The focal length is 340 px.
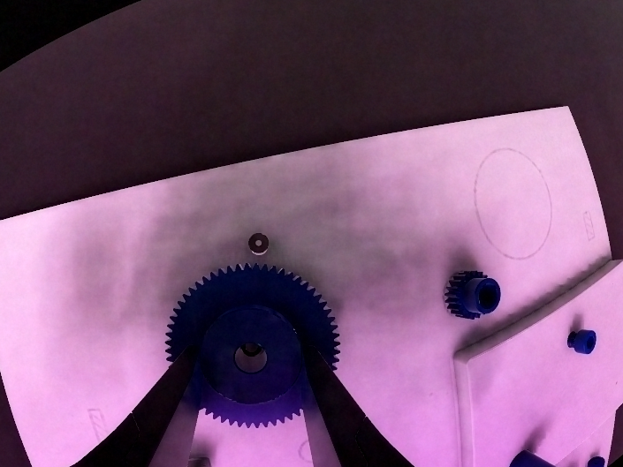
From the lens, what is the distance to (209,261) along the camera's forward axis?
0.454ft

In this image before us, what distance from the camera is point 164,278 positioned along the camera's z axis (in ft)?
0.44

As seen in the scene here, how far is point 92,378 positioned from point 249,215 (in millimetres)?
108

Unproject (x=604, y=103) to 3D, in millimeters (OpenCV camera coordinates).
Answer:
(262, -99, 201)

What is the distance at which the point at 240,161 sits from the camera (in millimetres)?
151

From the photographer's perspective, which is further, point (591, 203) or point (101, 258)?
point (591, 203)

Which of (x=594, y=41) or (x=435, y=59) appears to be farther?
(x=594, y=41)

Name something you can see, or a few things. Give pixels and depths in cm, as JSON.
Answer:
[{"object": "blue cylinder", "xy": [532, 465], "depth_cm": 12.1}, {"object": "large blue gear", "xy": [225, 299], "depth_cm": 11.2}]

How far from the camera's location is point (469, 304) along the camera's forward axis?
13.6 centimetres

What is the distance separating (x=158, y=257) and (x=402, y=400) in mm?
130

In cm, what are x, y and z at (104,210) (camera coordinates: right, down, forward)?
(-9.4, -0.9, 13.3)

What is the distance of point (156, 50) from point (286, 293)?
0.15m

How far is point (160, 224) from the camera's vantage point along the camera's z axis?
13.7cm

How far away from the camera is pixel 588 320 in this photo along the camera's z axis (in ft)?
0.49

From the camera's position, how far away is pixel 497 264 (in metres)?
0.16

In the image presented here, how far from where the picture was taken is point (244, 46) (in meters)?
0.16

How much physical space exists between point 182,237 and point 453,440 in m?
0.17
